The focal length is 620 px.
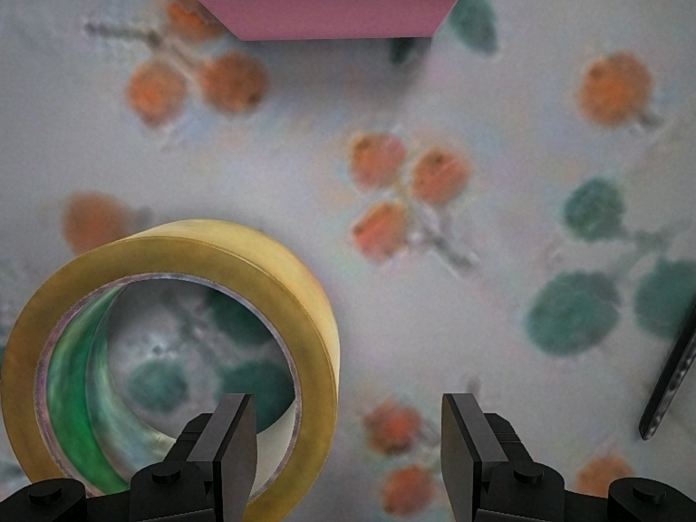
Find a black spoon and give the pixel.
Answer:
(682, 361)

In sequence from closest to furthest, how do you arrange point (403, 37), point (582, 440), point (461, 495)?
point (461, 495)
point (403, 37)
point (582, 440)

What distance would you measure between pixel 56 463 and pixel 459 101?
0.180m

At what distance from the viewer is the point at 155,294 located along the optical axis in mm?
236

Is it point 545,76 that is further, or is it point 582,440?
point 582,440

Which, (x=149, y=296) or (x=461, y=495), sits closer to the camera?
(x=461, y=495)

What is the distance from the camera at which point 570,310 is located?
237mm

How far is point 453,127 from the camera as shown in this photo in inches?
8.89

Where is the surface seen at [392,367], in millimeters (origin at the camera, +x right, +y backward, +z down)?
(17, -241, 41)

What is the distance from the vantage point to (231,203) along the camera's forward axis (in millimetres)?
231

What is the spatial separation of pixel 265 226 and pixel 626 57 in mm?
143

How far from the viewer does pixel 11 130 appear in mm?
227

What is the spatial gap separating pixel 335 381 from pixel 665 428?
143 millimetres

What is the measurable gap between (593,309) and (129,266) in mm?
167

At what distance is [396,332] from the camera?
0.238 m

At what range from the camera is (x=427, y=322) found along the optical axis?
238mm

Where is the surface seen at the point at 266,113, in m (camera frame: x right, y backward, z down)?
(-0.029, -0.225, -0.053)

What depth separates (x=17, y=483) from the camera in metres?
0.249
